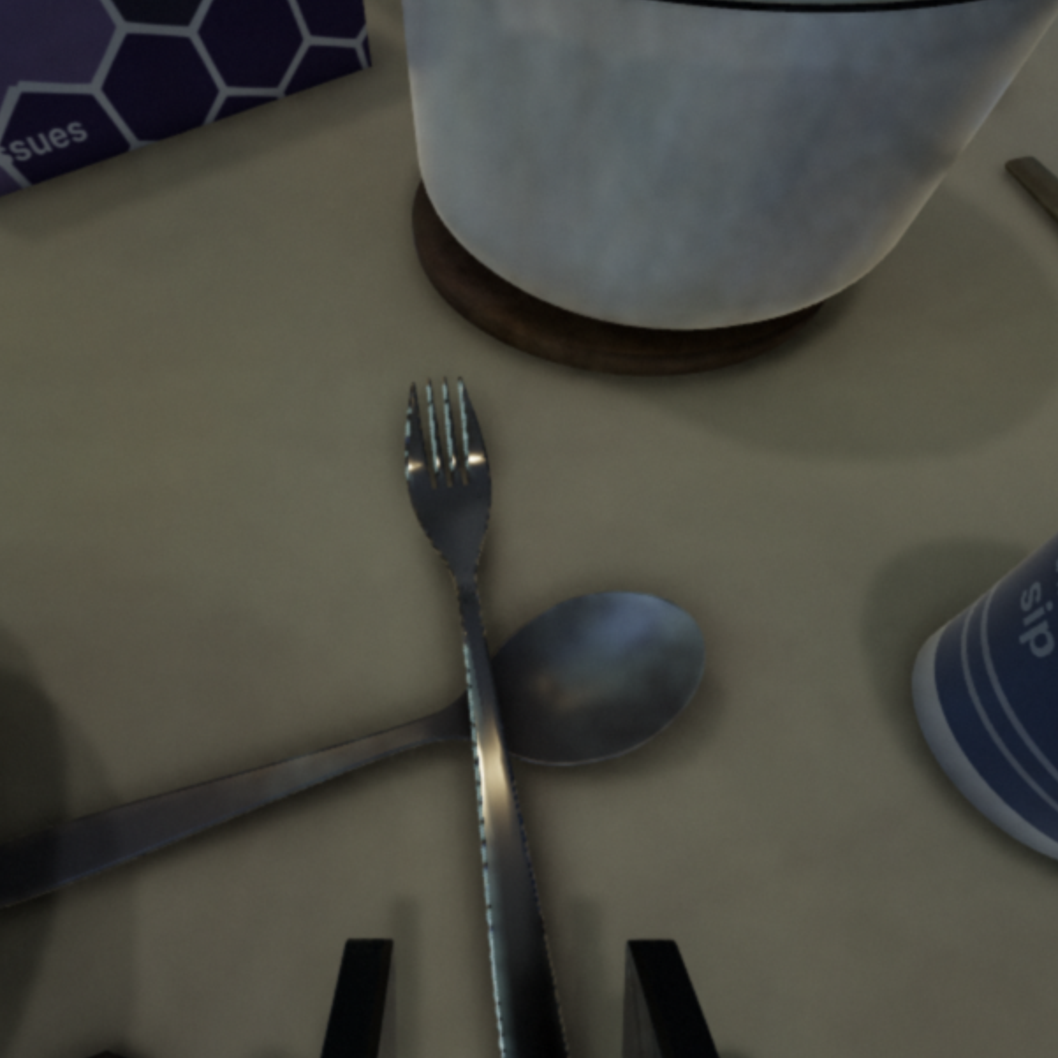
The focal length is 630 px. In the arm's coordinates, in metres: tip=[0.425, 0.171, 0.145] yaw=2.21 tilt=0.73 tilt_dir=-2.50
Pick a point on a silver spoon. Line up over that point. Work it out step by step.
Silver spoon: at (574, 676)
Where the gripper would land: (496, 961)
Gap right in the image ≈ 0.023 m
Gap up in the image ≈ 0.060 m
Image right, in the arm's axes = (cos(yaw), sin(yaw)) = (cos(2.21), sin(2.21)) = (-0.597, 0.803)
Image up, in the arm's axes = (-sin(yaw), cos(yaw)) = (-0.803, -0.597)
Move = gap right × image right + gap up × image up = 0.023 × (-0.597, 0.803) + 0.060 × (-0.803, -0.597) = (-0.062, -0.017) m
Target = tip + move = (0.425, 0.171) + (-0.062, -0.017) = (0.363, 0.154) m
Distance to move = √((-0.062)² + (-0.017)²) = 0.064 m
Already lined up (within 0.02 m)? 0.064 ≥ 0.02, so no
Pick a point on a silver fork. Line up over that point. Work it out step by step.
Silver fork: at (544, 1044)
Where the gripper would land: (496, 961)
Gap right in the image ≈ 0.010 m
Gap up in the image ≈ -0.014 m
Image right, in the arm's axes = (cos(yaw), sin(yaw)) = (cos(2.21), sin(2.21)) = (-0.597, 0.803)
Image up, in the arm's axes = (-sin(yaw), cos(yaw)) = (-0.803, -0.597)
Move = gap right × image right + gap up × image up = 0.010 × (-0.597, 0.803) + (-0.014) × (-0.803, -0.597) = (0.005, 0.016) m
Target = tip + move = (0.425, 0.171) + (0.005, 0.016) = (0.430, 0.187) m
Distance to move = √(0.005² + 0.016²) = 0.017 m
Already lined up (within 0.02 m)? 0.017 < 0.02, so yes
